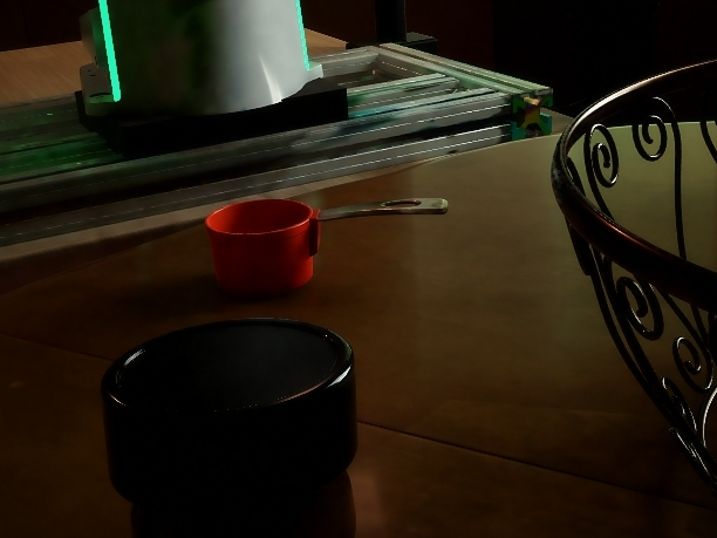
(1) What's the z-distance of the red measuring cup at (x=286, y=240) from the camera? In centimetres, please. Return JSON.
Solution: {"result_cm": 54.4}
(2) Tell me the distance from the camera to the surface at (x=213, y=475). In centimetres, please. Return JSON.
Solution: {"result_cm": 19.3}
(3) Taking 8 cm as the threshold, is the surface at (x=202, y=495) beyond it from the camera? Return JSON.
Solution: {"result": true}
(4) Are the camera and the surface at (x=431, y=420) separated by more than 69 cm? Return JSON.
Solution: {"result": false}
(5) Checking: how far is the surface at (x=334, y=42) from my camera right now? In centimetres, please. Return JSON.
Solution: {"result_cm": 129.9}
(6) The surface at (x=168, y=270) — depth? In centimetres, please. Return JSON.
Solution: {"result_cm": 59.7}
